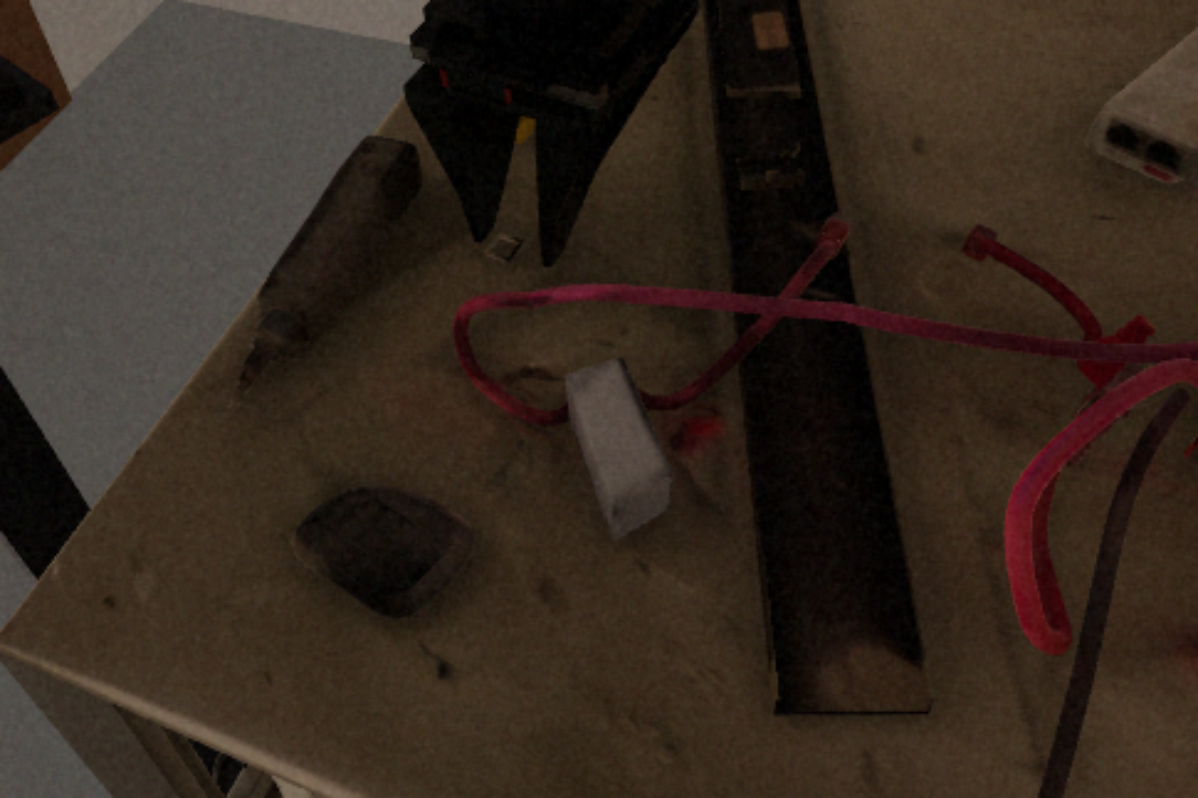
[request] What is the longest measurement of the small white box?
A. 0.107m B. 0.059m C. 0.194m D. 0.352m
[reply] B
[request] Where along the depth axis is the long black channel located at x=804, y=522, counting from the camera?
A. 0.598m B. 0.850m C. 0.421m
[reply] C
